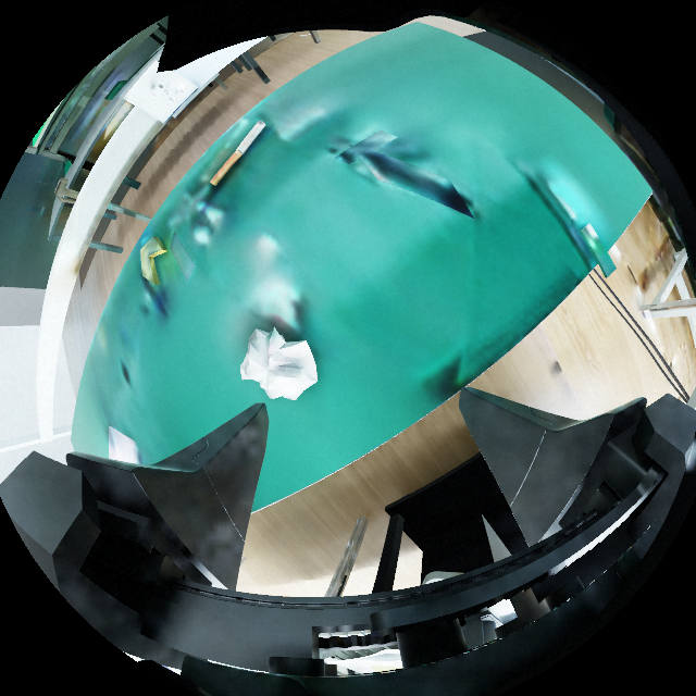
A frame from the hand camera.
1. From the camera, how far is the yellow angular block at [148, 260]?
About 34.8 cm.
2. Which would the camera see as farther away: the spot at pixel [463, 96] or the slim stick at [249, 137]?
The slim stick at [249, 137].
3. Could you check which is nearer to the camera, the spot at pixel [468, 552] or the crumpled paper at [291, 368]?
The crumpled paper at [291, 368].
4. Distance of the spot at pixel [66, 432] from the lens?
About 59.3 cm.
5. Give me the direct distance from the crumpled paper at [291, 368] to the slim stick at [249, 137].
About 35.5 cm.
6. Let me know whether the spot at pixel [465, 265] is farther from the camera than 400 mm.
No.
